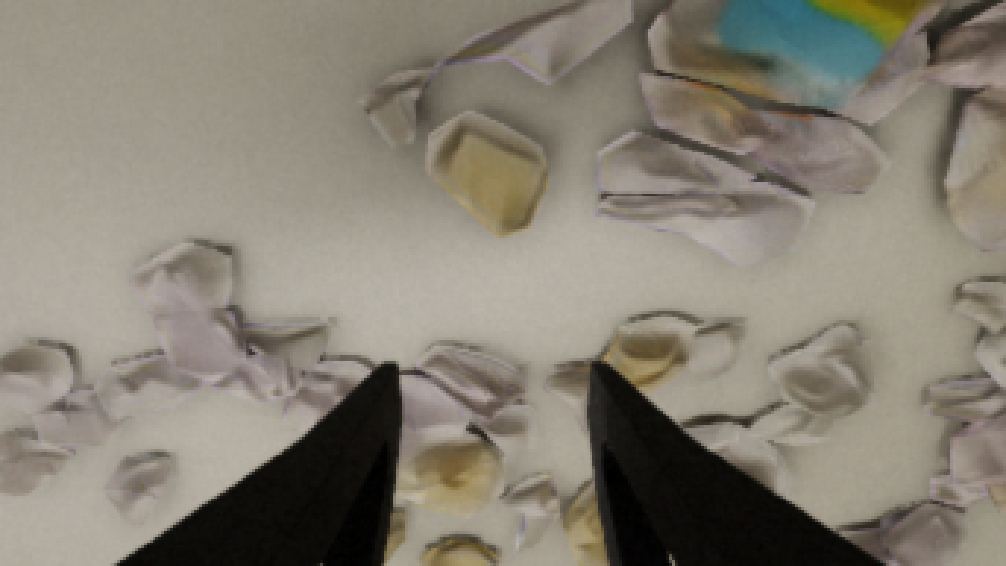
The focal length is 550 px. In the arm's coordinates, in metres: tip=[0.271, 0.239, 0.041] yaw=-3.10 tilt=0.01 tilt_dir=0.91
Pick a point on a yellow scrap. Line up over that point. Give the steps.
Yellow scrap: pixel (476, 162)
Going straight down, the gripper lands at: (494, 255)
Error right in the picture ≈ -0.005 m
Error up in the picture ≈ 0.030 m
Picture right, in the arm's axes = (cos(yaw), sin(yaw)) = (cos(-3.10), sin(-3.10)) = (-0.999, -0.042)
Picture up, in the arm's axes = (-sin(yaw), cos(yaw)) = (0.042, -0.999)
Move = error right × picture right + error up × picture up = -0.005 × (-0.999, -0.042) + 0.030 × (0.042, -0.999) = (0.006, -0.030) m
Goal = tip + move = (0.271, 0.239) + (0.006, -0.030) = (0.277, 0.209) m
Distance to move = √(0.006² + (-0.030)²) = 0.031 m
Already lined up (within 0.02 m)? 0.031 ≥ 0.02, so no
